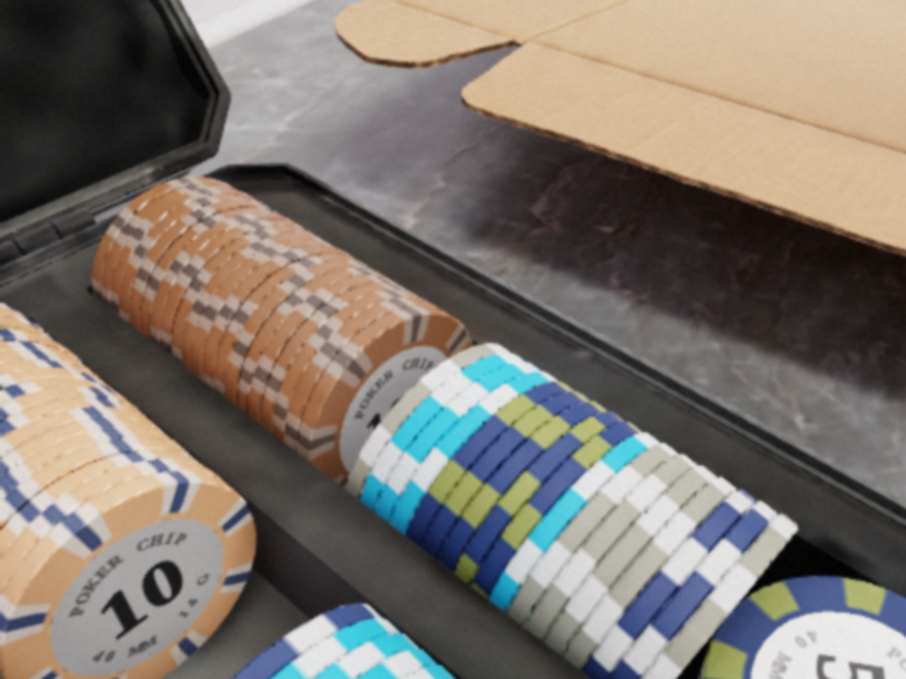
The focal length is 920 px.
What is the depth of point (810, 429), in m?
0.229
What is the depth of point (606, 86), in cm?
26.3
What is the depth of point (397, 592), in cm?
13.1
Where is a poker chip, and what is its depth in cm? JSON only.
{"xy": [569, 504], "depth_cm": 12.6}
